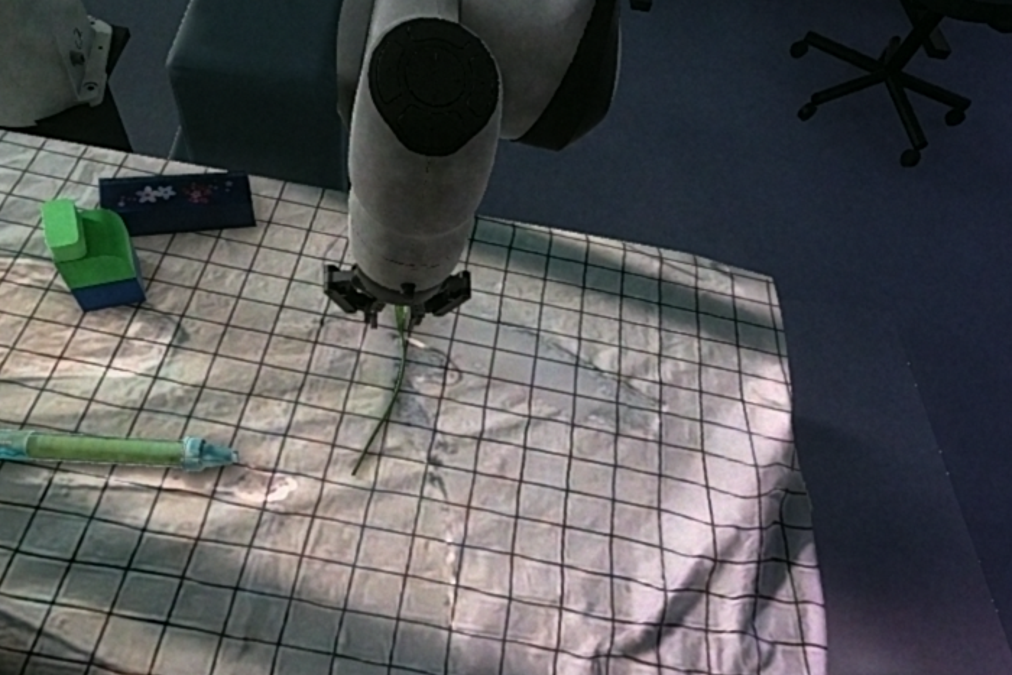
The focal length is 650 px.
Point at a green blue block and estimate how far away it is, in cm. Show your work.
Pixel: (100, 243)
Edges: (81, 211), (95, 284)
Span in the image = sqrt((95 - 81)^2 + (284 - 211)^2) = 74 px
Actual span ≈ 7.3 cm
Depth = focal length * actual span / span in the image = 650 * 7.3 / 74 = 64.1 cm
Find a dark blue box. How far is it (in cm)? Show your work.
Pixel: (219, 204)
Edges: (175, 174), (178, 232)
Span in the image = sqrt((178 - 175)^2 + (232 - 174)^2) = 58 px
Actual span ≈ 6.3 cm
Depth = focal length * actual span / span in the image = 650 * 6.3 / 58 = 70.6 cm
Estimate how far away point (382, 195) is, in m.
0.377
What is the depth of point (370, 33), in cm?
38.0
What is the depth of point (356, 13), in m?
0.387
